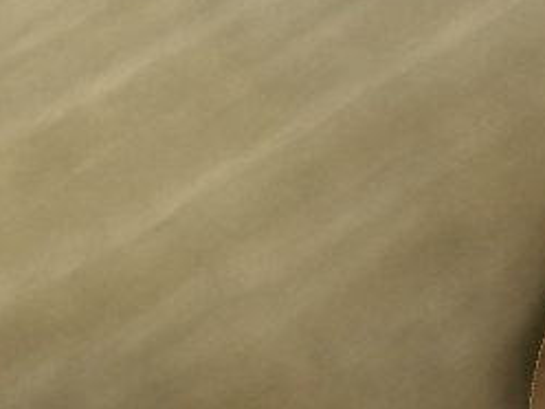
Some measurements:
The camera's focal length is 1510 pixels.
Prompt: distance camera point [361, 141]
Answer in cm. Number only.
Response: 21.2

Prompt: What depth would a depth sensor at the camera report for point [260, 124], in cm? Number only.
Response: 21.2

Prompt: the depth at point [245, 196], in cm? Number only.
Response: 21.4

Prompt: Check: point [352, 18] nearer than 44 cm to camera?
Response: Yes.

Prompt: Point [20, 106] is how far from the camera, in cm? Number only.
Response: 21.4

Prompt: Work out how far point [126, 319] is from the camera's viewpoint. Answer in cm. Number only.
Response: 21.9

